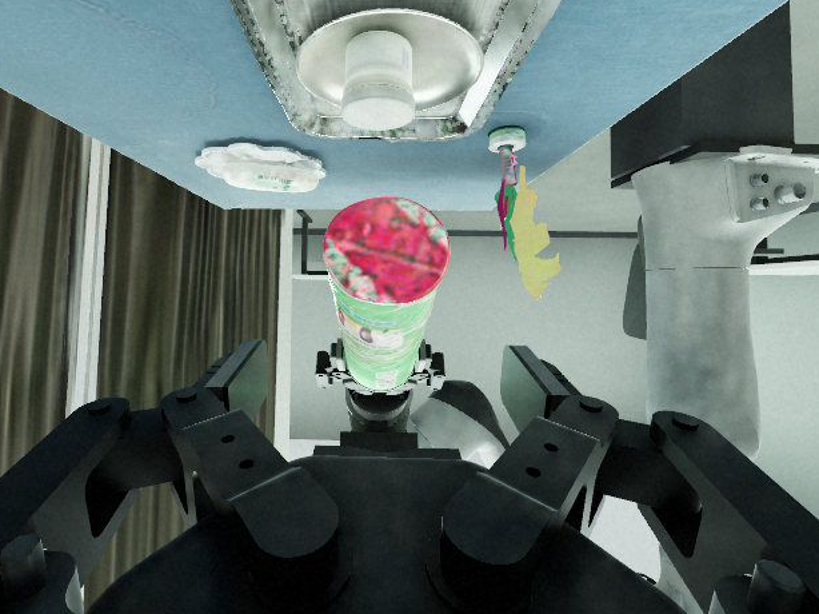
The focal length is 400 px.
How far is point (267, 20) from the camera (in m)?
0.253
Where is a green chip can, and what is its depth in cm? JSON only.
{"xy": [404, 272], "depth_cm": 21.4}
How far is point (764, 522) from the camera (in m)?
0.065
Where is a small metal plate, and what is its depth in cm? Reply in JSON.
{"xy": [436, 66], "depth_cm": 31.3}
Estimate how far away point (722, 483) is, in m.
0.074
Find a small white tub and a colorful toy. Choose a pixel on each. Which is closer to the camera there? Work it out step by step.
Small white tub: pixel (368, 54), depth ≈ 26.8 cm
Colorful toy: pixel (520, 212), depth ≈ 42.8 cm
Compare the depths: 26.8 < 42.8
Answer: small white tub
